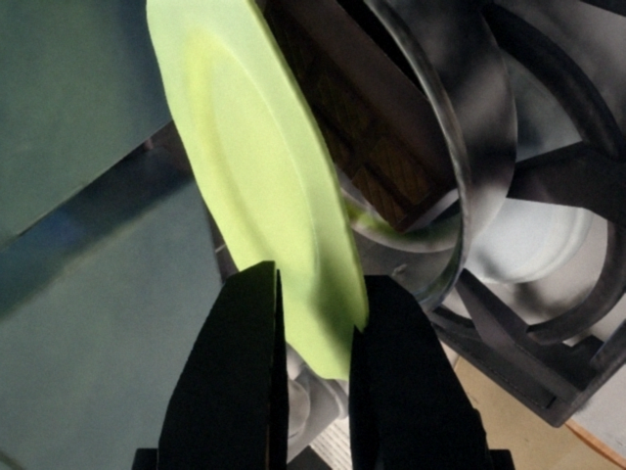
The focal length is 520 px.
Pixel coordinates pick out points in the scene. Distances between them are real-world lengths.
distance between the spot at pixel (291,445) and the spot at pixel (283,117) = 304 mm
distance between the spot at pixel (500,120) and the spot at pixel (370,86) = 32 mm
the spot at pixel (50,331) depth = 178 mm
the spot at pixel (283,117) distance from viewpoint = 83 mm
